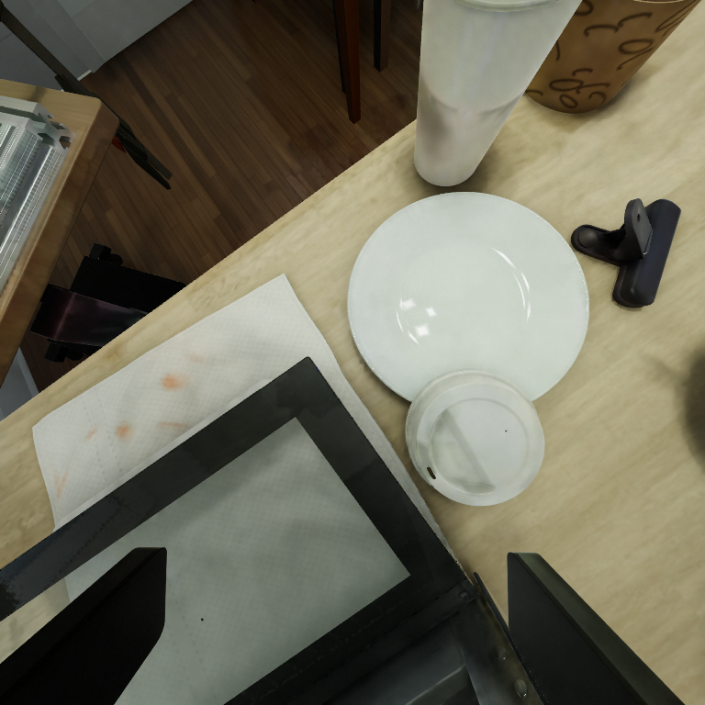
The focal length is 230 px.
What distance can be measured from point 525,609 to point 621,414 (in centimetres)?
20.0

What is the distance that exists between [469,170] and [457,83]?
6.9cm

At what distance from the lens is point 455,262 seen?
0.191 m

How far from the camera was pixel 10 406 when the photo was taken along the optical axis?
112.0 centimetres

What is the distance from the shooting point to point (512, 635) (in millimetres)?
56

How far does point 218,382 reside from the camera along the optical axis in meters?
0.198

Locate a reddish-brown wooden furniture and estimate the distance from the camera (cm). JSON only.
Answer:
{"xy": [352, 97], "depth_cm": 115.4}

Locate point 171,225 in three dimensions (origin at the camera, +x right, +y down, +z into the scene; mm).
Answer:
(-1025, -719, 1297)

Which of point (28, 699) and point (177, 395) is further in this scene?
point (177, 395)

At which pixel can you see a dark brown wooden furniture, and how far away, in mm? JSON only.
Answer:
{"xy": [379, 26], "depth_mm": 1140}

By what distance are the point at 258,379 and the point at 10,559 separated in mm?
266

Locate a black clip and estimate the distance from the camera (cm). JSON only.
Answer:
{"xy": [643, 255], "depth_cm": 16.8}

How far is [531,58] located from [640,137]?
0.173 m

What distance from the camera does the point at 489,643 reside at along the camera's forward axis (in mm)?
122

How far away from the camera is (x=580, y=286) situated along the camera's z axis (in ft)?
0.542

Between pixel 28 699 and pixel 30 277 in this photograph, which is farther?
pixel 30 277

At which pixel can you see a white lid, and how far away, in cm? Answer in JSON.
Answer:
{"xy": [471, 454], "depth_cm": 14.9}

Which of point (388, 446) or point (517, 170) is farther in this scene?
point (517, 170)

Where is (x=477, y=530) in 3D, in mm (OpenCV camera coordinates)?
(92, 131, 169)

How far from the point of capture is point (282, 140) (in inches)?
51.35

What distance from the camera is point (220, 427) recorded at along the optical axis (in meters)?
0.135

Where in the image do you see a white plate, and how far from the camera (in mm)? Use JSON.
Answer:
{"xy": [506, 273], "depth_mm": 187}
